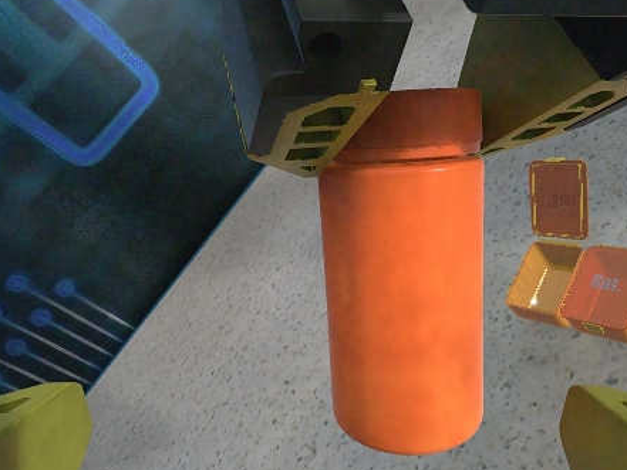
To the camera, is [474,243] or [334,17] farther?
[474,243]

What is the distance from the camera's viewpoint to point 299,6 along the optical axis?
0.08 metres

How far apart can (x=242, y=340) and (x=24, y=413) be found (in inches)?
12.80

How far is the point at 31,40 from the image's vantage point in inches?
18.28

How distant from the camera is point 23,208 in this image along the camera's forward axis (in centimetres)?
48.5

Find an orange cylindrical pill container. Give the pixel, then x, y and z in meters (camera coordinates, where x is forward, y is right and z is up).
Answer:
[408,357], at (0.139, 0.028, -0.035)

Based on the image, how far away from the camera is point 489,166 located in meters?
0.33

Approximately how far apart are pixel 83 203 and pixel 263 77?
486mm

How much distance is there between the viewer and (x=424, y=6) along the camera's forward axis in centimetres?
56.7

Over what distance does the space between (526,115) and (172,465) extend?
13.66 inches

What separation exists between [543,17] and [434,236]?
0.06 meters

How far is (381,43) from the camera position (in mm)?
83

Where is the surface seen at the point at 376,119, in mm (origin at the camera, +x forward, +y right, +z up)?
(127, 17, 31)

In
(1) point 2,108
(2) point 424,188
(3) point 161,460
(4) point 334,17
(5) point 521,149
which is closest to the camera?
(4) point 334,17

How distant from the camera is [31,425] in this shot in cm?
8.0

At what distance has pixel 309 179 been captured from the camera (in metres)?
0.49

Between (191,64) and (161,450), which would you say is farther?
(191,64)

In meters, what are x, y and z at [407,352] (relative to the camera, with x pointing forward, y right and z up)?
(0.139, 0.027, -0.034)
